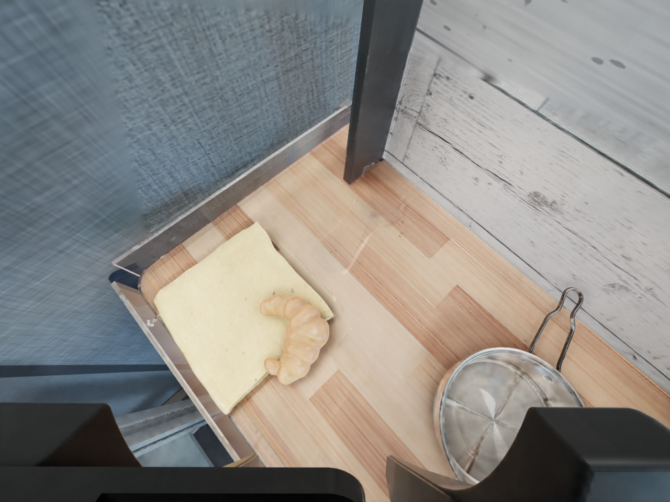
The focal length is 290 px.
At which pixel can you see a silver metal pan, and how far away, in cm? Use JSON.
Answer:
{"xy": [473, 400], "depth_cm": 21.0}

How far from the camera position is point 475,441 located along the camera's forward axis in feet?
0.658

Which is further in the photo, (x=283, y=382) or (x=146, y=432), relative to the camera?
(x=146, y=432)

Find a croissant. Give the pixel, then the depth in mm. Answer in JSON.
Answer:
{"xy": [307, 343], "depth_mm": 201}

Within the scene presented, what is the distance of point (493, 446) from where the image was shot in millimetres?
199

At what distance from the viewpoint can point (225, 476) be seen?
33mm

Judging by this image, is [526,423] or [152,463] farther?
[152,463]

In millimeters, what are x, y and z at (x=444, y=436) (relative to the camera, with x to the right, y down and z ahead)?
(68, 115, 177)

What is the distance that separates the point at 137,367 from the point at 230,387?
12.18 inches

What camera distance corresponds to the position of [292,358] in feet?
0.659

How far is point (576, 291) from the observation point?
0.204 metres

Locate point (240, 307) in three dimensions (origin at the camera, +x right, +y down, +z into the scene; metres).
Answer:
(-0.075, 0.045, 0.227)

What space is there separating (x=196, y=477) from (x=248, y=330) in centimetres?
19.7

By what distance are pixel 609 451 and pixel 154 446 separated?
50.0 centimetres

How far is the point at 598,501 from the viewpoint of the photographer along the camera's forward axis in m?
0.039

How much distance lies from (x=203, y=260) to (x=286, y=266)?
0.228 feet

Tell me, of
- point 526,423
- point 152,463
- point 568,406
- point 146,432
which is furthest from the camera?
point 152,463

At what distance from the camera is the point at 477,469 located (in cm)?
19.4

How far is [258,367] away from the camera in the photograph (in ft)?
0.684
